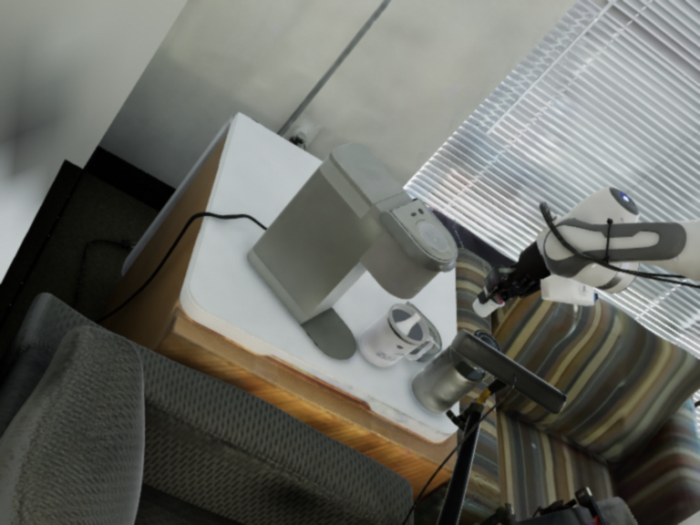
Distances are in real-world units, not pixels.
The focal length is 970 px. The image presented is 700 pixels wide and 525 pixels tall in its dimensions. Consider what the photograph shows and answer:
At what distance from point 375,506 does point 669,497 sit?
0.968m

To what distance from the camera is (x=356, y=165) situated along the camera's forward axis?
1.667 meters

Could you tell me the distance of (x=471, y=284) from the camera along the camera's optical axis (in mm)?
2308

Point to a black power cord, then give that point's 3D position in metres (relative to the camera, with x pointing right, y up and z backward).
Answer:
[100, 320], at (-0.568, -0.132, -2.205)

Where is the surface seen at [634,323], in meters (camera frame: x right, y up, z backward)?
(0.710, -0.151, -2.413)

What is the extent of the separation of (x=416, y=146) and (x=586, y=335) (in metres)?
0.681

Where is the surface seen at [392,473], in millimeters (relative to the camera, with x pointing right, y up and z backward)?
(78, -386, -1773)

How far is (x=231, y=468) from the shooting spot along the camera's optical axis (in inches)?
63.86

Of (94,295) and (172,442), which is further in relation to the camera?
(94,295)

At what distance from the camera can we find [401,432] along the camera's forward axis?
5.986 feet

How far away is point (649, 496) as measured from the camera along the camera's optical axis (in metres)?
2.379

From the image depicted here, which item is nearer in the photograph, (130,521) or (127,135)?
(130,521)

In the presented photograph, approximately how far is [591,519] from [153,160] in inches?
60.12

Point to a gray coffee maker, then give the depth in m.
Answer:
(312, 263), 1.724 m

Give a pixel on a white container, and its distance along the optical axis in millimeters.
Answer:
(381, 344), 1798 millimeters

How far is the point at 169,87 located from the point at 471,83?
2.576 ft

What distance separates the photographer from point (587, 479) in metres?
2.426

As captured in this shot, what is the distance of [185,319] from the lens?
167.7 cm

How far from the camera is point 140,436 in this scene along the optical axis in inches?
56.39

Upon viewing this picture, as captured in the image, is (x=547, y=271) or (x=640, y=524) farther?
(x=640, y=524)

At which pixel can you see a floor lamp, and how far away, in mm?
(338, 62), 2134 mm
